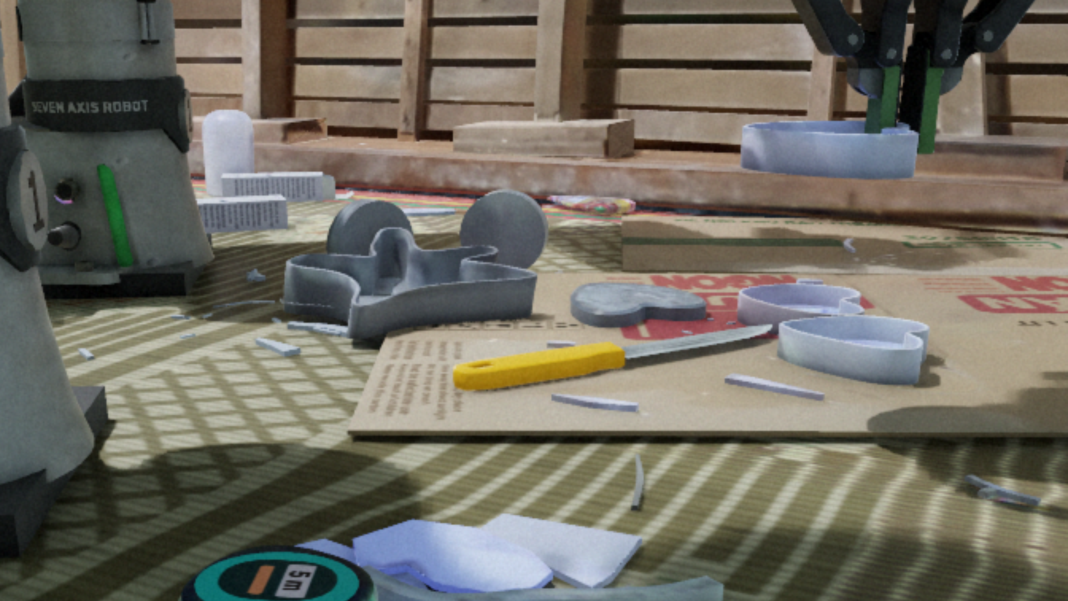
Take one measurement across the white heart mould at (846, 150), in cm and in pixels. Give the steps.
Real size ~ 7.7 cm
Endpoints: (740, 150), (917, 150)
Size in the image = 917 - 740 = 177 px
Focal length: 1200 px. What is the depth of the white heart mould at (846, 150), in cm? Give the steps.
Depth = focal length * real size / size in the image = 1200 * 7.7 / 177 = 52.2 cm
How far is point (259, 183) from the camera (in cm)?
132.8
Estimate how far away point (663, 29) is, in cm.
131.8
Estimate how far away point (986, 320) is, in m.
0.773
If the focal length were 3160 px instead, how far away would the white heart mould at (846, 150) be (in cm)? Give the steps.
Depth = focal length * real size / size in the image = 3160 * 7.7 / 177 = 137.5 cm
